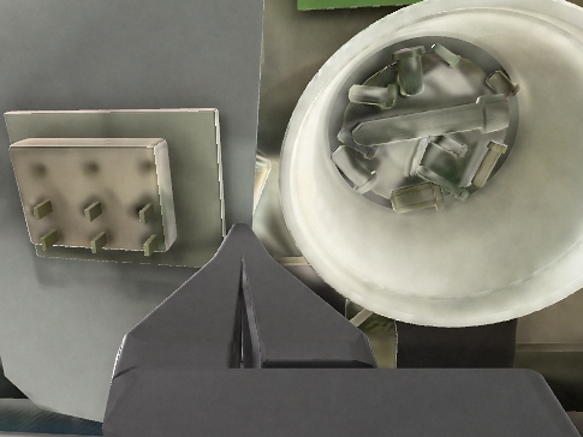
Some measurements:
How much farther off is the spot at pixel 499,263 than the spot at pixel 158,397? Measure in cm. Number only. 13.0
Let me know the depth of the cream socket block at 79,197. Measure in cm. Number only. 12.9
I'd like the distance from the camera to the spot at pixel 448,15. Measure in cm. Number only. 14.7
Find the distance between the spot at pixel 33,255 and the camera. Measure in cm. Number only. 15.7
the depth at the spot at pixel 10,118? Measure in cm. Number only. 13.2
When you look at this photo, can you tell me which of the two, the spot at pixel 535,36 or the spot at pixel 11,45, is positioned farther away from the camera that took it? spot at pixel 535,36
